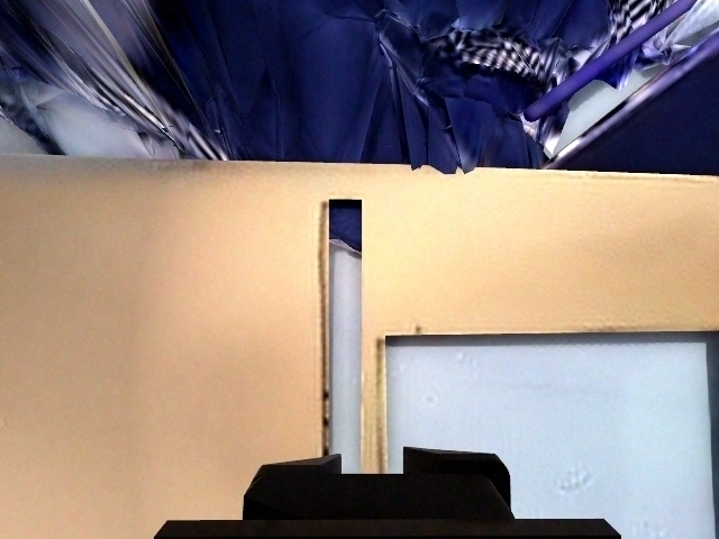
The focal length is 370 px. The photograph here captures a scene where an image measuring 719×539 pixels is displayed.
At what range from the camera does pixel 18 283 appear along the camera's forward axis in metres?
0.212

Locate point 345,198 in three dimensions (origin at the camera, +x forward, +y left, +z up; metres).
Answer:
(0.211, 0.008, 0.041)

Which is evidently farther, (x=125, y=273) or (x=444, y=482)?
(x=125, y=273)

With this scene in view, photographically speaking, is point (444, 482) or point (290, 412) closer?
point (444, 482)

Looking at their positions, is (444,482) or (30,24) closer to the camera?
(444,482)

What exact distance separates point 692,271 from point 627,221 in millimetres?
46

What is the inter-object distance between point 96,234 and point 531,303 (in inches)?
9.88

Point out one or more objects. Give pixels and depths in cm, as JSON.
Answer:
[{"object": "purple pen", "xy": [655, 25], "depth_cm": 21.7}]

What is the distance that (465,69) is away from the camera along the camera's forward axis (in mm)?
201

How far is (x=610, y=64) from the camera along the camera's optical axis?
21.8 centimetres

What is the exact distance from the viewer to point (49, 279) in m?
0.212

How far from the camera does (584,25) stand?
0.217 meters

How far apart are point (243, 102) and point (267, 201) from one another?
0.173 ft

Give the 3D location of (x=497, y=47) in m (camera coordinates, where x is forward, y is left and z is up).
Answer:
(0.193, -0.071, 0.115)

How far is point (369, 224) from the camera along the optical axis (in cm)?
21.1

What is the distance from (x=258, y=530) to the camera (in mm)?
83

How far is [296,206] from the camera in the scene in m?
0.211
